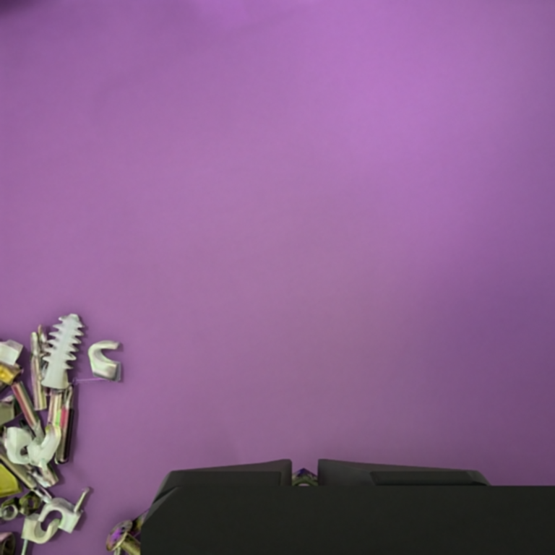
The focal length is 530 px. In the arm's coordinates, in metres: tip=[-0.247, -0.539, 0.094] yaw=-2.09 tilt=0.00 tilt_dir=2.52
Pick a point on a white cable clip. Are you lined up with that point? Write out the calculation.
White cable clip: pixel (70, 516)
Going straight down, the gripper lands at: (297, 421)
Gap right in the image: about -0.087 m
Gap up in the image: about -0.035 m
Image right, in the arm's axes = (cos(yaw), sin(yaw)) = (cos(-2.09), sin(-2.09)) = (-0.496, -0.868)
Image up, in the arm's axes = (-sin(yaw), cos(yaw)) = (0.868, -0.496)
Move = gap right * image right + gap up * image up = -0.087 * (-0.496, -0.868) + (-0.035) * (0.868, -0.496) = (0.013, 0.093) m
Goal = tip + move = (-0.247, -0.539) + (0.013, 0.093) = (-0.234, -0.446) m
Length of the move = sqrt(0.013^2 + 0.093^2) = 0.094 m
Lined up (within 0.02 m)? 0.094 >= 0.02, so no
